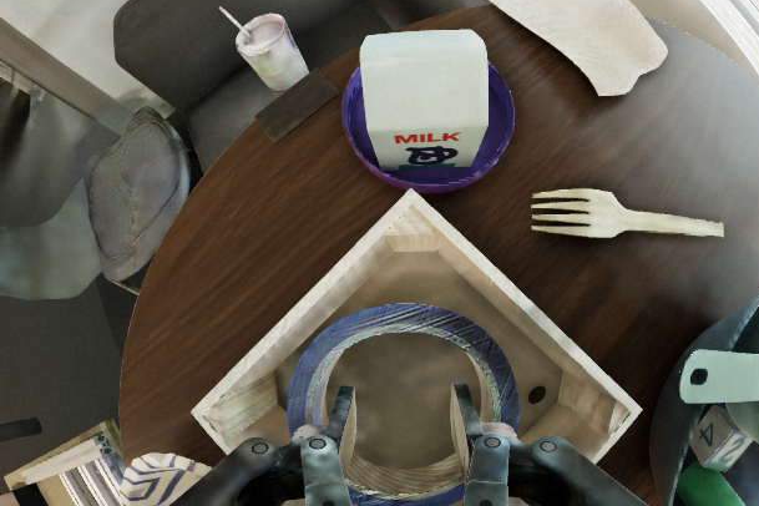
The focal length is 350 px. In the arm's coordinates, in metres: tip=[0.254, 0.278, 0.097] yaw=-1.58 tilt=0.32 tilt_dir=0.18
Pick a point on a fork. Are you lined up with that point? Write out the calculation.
Fork: at (601, 203)
Spot straight below the gripper: (405, 386)
Gap right in the picture: about 0.106 m
Gap up in the picture: about 0.093 m
Picture right, in the arm's axes = (cos(yaw), sin(yaw)) = (cos(-1.58), sin(-1.58)) = (-0.009, -1.000)
Picture up, in the arm's axes = (-sin(yaw), cos(yaw)) = (1.000, -0.009)
Move = gap right * picture right + gap up * picture up = 0.106 * (-0.009, -1.000) + 0.093 * (1.000, -0.009) = (0.092, -0.107) m
New position = tip + move = (0.254, 0.278) + (0.092, -0.107) = (0.346, 0.171) m
Length of the move = sqrt(0.092^2 + (-0.107)^2) = 0.141 m
Lined up (within 0.02 m)? 0.141 >= 0.02, so no
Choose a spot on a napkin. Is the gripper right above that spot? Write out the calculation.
Napkin: at (555, 16)
Spot straight below the gripper: (405, 386)
Gap right in the picture: about 0.108 m
Gap up in the picture: about 0.233 m
Picture right, in the arm's axes = (cos(yaw), sin(yaw)) = (cos(-1.58), sin(-1.58)) = (-0.009, -1.000)
Picture up, in the arm's axes = (-sin(yaw), cos(yaw)) = (1.000, -0.009)
Move = gap right * picture right + gap up * picture up = 0.108 * (-0.009, -1.000) + 0.233 * (1.000, -0.009) = (0.232, -0.110) m
New position = tip + move = (0.254, 0.278) + (0.232, -0.110) = (0.486, 0.168) m
Length of the move = sqrt(0.232^2 + (-0.110)^2) = 0.257 m
Lined up (within 0.02 m)? 0.257 >= 0.02, so no
